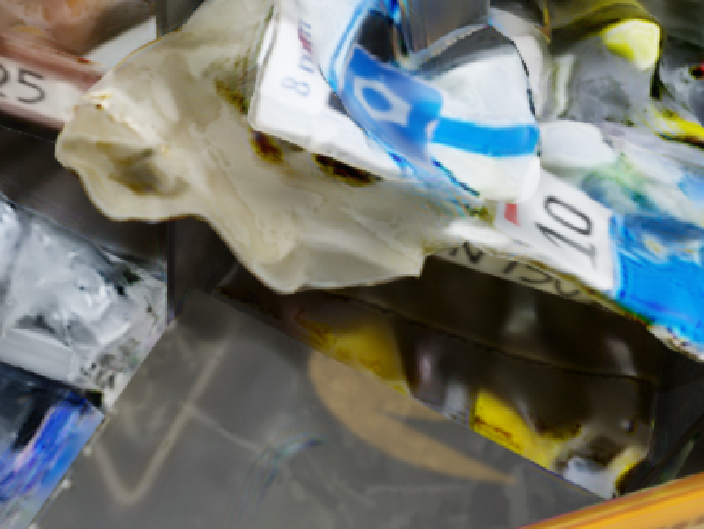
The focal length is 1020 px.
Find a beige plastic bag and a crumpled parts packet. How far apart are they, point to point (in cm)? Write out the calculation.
Beige plastic bag: pixel (145, 135), depth ~ 30.0 cm
Crumpled parts packet: pixel (331, 62), depth ~ 33.3 cm
Difference in the image plane ~ 6.1 cm
Depth difference = 33.3 - 30.0 = 3.3 cm
Distance = sqrt(difference in the image plane**2 + depth difference**2) = sqrt(6.1**2 + 3.3**2) = 6.9 cm
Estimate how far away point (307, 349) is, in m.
0.45
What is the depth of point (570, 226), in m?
0.33
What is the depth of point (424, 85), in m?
0.34
